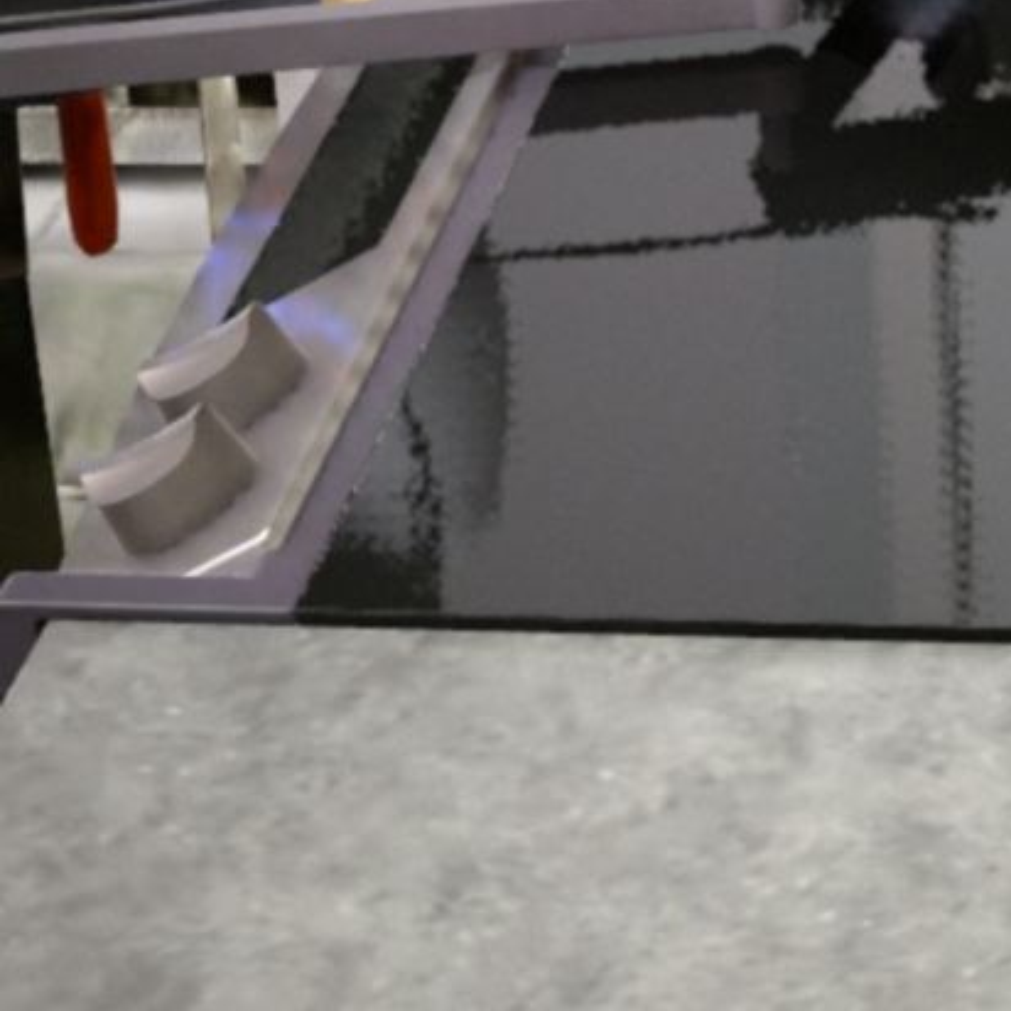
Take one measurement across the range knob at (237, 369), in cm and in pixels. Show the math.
Real size ≈ 5.2 cm
Edge pixels: (158, 412), (294, 339)
Size in the image = √((294 - 158)² + (412 - 339)²) = 154 px
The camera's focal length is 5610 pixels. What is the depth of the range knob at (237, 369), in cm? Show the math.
Distance = focal length · real size / size in the image = 5610 · 5.2 / 154 = 189.4 cm
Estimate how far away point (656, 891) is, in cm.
159.0
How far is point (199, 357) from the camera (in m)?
1.89
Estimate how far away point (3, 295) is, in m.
2.68
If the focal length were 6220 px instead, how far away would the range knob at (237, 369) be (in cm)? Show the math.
Distance = focal length · real size / size in the image = 6220 · 5.2 / 154 = 210.0 cm
